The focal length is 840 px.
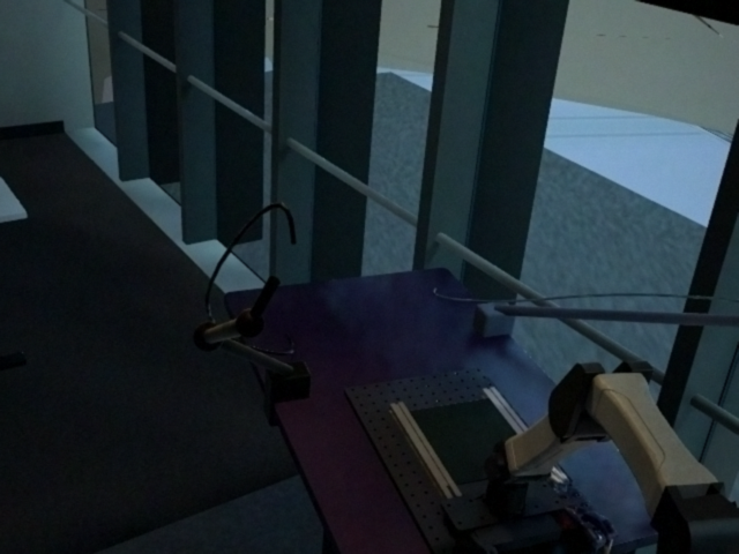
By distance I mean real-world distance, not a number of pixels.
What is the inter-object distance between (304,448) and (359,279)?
652mm

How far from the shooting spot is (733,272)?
184.1 cm

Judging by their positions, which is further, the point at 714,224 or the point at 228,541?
the point at 228,541

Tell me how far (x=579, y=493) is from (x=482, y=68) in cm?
144.4

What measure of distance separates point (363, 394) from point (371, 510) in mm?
303

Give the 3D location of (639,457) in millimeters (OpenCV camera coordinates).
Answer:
(293, 196, 911)

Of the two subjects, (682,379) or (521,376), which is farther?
(682,379)

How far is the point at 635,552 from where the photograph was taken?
86.56 inches

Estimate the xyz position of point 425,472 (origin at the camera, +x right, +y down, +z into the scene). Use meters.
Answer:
(0.097, 0.339, 1.454)

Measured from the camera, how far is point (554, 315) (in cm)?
181.5

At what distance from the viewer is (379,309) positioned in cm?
196.2

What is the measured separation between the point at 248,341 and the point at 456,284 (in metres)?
0.576

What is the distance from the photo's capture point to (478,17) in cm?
240.4

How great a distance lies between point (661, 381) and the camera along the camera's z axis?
6.746ft

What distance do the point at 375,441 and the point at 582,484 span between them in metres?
0.375

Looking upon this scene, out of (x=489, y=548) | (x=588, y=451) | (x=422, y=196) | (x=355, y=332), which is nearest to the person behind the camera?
(x=489, y=548)

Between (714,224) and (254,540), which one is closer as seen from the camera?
(714,224)

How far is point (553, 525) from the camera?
4.411ft

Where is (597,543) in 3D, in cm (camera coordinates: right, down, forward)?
(35.3, 41.2, 130.0)

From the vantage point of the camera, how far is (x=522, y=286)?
7.920 ft

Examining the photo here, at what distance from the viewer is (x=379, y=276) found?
6.912 ft

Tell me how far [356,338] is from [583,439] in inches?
32.27

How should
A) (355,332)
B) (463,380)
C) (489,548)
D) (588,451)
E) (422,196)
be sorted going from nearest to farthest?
(489,548), (588,451), (463,380), (355,332), (422,196)
